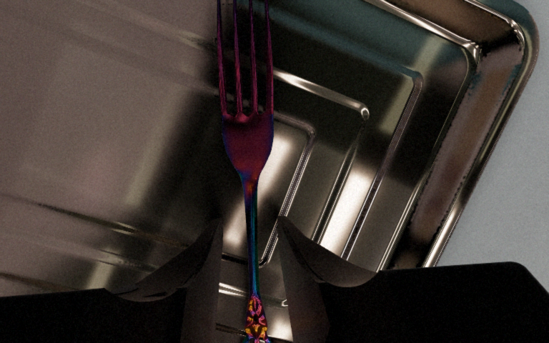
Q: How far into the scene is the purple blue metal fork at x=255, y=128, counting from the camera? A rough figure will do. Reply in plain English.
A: The purple blue metal fork at x=255, y=128 sits about 0.14 meters away.
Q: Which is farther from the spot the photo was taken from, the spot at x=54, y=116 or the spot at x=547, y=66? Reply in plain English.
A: Farther: the spot at x=547, y=66
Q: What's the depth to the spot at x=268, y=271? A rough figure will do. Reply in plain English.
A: Around 0.16 meters.
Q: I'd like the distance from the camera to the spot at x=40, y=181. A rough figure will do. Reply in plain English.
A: Maybe 0.14 meters.
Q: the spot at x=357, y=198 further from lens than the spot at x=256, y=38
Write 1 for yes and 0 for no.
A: 1
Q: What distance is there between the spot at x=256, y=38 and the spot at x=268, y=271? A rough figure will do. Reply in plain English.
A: approx 0.13 meters
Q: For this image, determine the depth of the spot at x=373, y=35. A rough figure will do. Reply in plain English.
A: About 0.14 meters.
